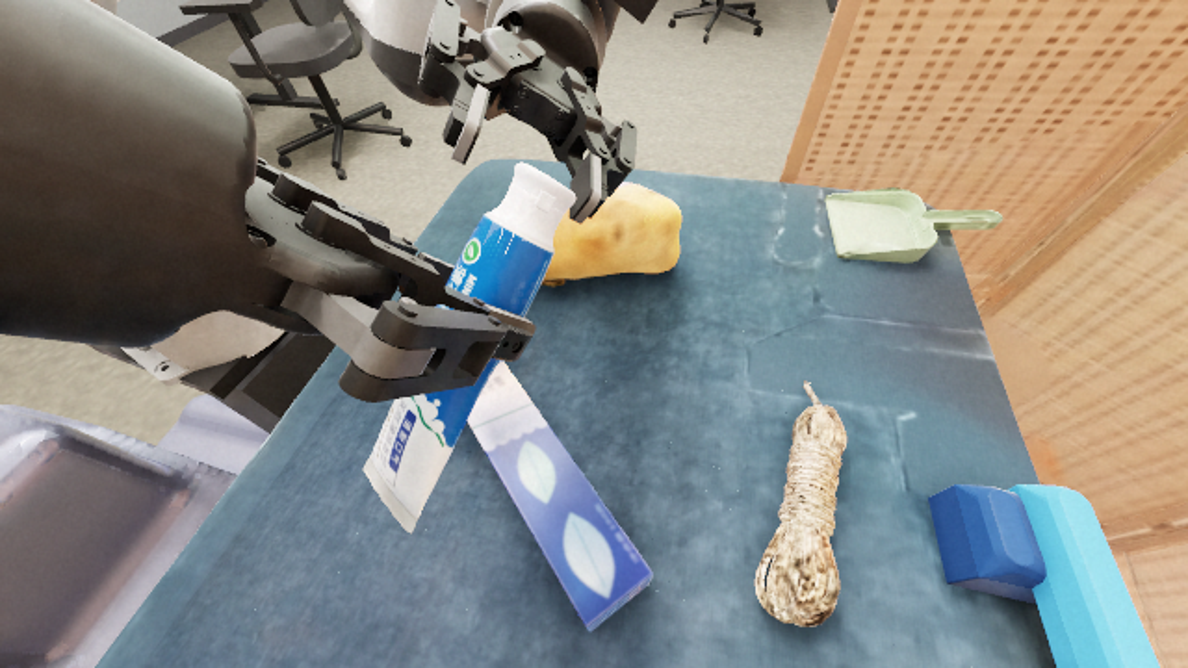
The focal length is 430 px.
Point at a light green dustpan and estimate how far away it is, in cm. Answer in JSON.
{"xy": [904, 219], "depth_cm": 57.8}
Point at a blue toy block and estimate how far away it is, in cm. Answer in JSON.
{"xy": [1042, 566], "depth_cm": 28.3}
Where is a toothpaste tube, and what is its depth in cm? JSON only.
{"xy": [502, 240], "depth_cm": 19.1}
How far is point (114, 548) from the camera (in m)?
0.482
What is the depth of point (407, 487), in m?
0.219
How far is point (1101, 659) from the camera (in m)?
0.245
